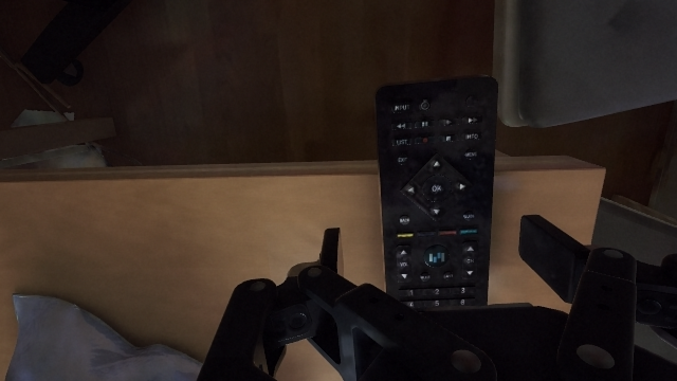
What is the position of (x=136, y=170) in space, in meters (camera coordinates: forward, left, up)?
(0.218, 0.133, 0.013)

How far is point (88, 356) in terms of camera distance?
21.1 centimetres

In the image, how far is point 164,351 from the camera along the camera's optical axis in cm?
22.7

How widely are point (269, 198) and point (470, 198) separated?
0.367 feet

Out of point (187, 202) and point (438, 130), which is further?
point (187, 202)

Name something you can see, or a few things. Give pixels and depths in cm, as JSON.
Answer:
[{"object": "black remote", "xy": [433, 220], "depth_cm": 16.7}]

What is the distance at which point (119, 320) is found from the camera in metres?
0.23

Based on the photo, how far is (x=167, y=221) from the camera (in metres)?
0.20

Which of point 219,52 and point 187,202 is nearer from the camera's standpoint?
point 187,202

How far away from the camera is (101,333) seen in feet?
0.73

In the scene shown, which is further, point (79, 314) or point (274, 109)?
point (274, 109)

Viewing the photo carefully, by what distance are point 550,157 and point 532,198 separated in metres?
0.04

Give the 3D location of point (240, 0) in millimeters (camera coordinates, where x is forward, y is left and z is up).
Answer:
(835, 248, 482)

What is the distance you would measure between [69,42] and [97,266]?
0.81 m

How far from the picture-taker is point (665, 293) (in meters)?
0.10

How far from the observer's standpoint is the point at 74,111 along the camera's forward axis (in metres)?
0.94

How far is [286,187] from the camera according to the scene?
0.19m

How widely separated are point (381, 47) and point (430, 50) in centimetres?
12.5
